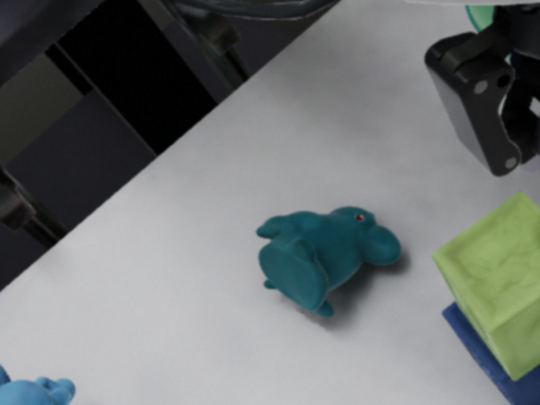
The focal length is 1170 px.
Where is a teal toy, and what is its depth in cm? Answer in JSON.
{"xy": [298, 239], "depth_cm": 64.2}
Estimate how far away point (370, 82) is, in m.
0.778
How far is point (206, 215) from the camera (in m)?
0.759
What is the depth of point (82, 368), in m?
0.720
